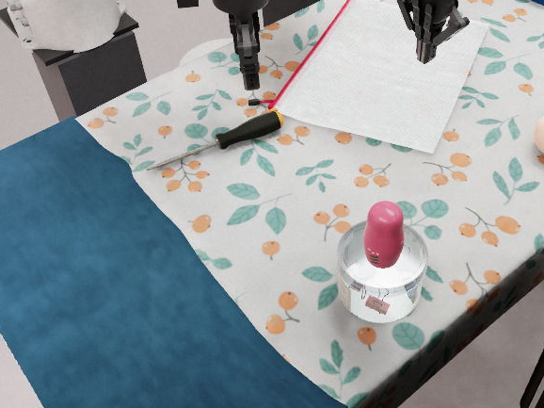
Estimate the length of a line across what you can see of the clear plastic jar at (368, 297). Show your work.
Physical size ≈ 8.7 cm
Endpoints: (338, 294), (417, 304)
Size in pixels = √((417 − 338)² + (304 − 294)²) = 80 px
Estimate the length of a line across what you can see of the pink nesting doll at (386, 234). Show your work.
Physical size ≈ 4.0 cm
Endpoints: (363, 234), (403, 234)
Size in pixels = 403 − 363 = 40 px
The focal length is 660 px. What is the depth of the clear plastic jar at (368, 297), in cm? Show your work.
Distance from the camera = focal length × physical size ÷ size in pixels = 660 × 8.7 ÷ 80 = 71.8 cm
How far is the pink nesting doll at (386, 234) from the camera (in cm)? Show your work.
Distance from the camera = focal length × physical size ÷ size in pixels = 660 × 4.0 ÷ 40 = 66.0 cm
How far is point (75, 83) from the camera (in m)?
1.10
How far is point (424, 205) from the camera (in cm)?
83.5
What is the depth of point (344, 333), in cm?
71.2
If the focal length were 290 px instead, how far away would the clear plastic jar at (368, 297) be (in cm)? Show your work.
Distance from the camera = focal length × physical size ÷ size in pixels = 290 × 8.7 ÷ 80 = 31.5 cm
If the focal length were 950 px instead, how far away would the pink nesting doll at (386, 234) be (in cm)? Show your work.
Distance from the camera = focal length × physical size ÷ size in pixels = 950 × 4.0 ÷ 40 = 95.0 cm
